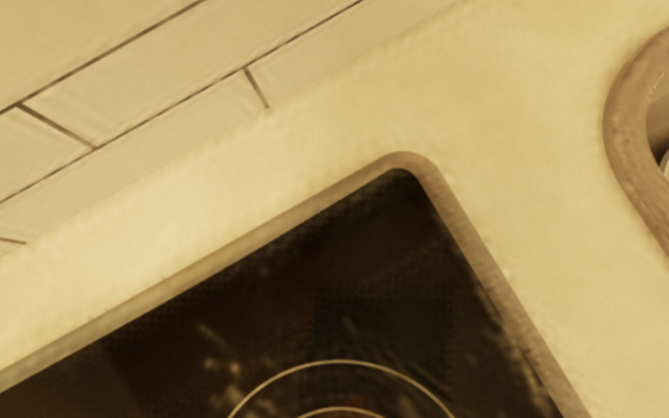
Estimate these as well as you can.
lens-to-spot at pixel (139,141) distance (cm):
18
the spot at pixel (222,117) depth (from camera) (cm):
19
the spot at pixel (187,380) z distance from camera (cm):
18
direct distance the spot at pixel (222,117)–the spot at pixel (387,187) (cm):
6
